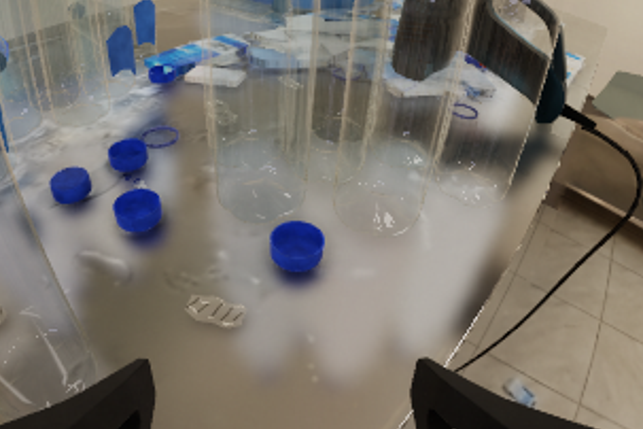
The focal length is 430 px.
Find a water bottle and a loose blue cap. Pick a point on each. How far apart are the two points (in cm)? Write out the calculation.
Water bottle: at (414, 96), depth ~ 18.8 cm
Loose blue cap: at (306, 243), depth ~ 23.7 cm
Offset in the image plane ~ 8.8 cm
Depth offset = 23.7 - 18.8 = 4.9 cm
Straight-line distance = sqrt(offset in the image plane**2 + depth offset**2) = sqrt(8.8**2 + 4.9**2) = 10.1 cm
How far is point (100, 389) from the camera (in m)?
0.076
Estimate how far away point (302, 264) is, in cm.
21.6
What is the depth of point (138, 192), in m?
0.255
